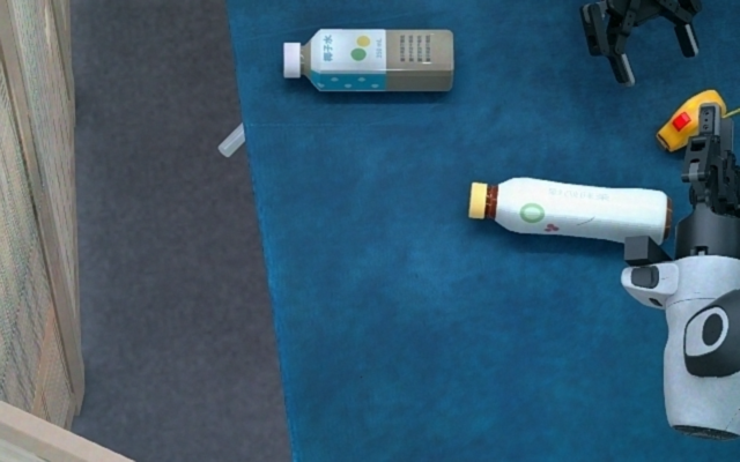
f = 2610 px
What is the direct line distance between the surface at (58, 114) and the square bottle at pixel (374, 54)? (Unit: feet)
Answer: 2.2 feet
How far is the surface at (591, 30) from me, looking through this camera? (Unit: feet)
Answer: 9.6 feet
So which is further, the surface at (58, 114) or the square bottle at pixel (374, 54)?
Answer: the surface at (58, 114)
What's the range from the camera to the surface at (683, 378)? (Unit: feet)
Answer: 8.5 feet
What's the camera's distance to the surface at (27, 195)? (Unit: feet)
Answer: 9.8 feet
Distance of the surface at (69, 134) from the lens? (Unit: feet)
Answer: 12.2 feet
